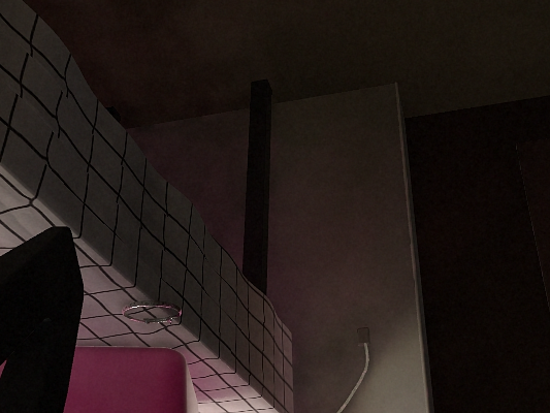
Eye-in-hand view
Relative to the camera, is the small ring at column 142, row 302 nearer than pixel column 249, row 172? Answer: yes
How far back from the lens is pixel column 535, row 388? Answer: 47.2 inches
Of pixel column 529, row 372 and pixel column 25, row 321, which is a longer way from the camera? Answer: pixel column 529, row 372
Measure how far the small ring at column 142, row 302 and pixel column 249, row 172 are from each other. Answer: 28.9 inches
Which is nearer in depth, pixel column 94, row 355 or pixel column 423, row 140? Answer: pixel column 94, row 355
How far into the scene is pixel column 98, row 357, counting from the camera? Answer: 28.5 inches
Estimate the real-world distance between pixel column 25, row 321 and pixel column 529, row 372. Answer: 49.2 inches
